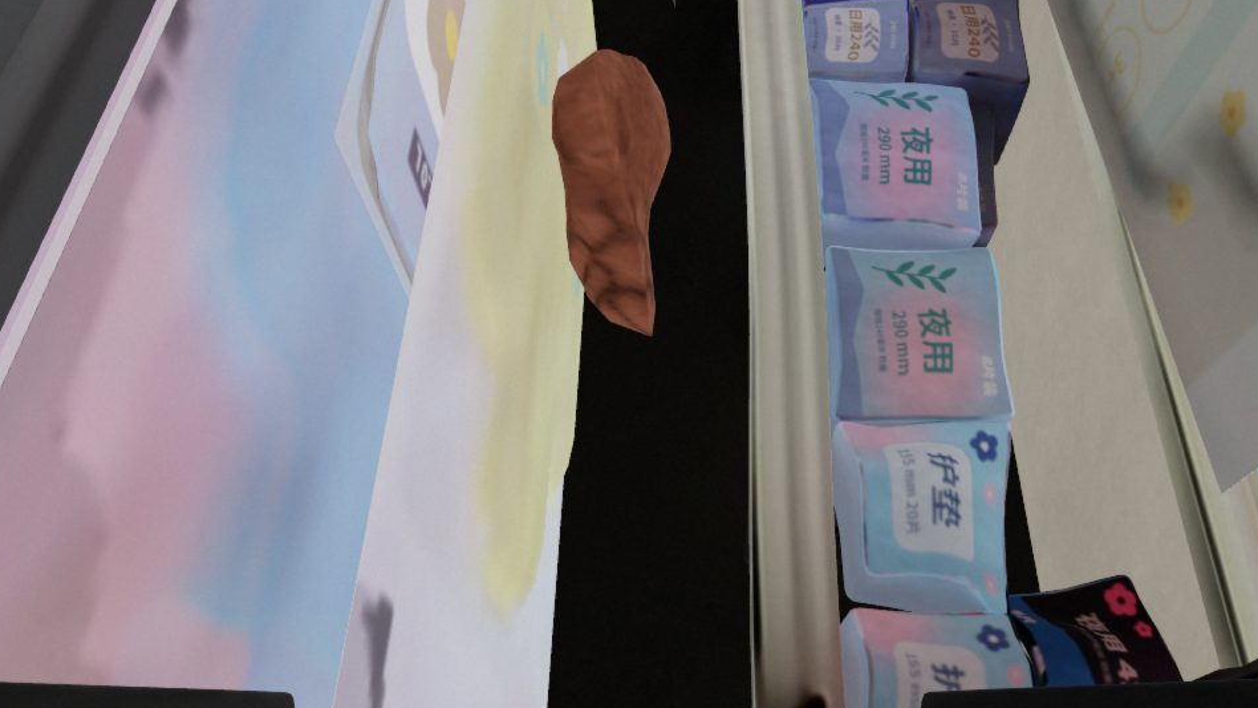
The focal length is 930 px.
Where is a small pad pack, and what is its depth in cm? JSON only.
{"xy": [942, 505], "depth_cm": 54.1}
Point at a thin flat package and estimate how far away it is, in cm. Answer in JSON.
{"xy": [469, 547], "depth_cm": 17.9}
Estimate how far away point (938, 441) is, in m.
0.566
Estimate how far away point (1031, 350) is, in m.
0.900
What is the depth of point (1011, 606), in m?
0.540
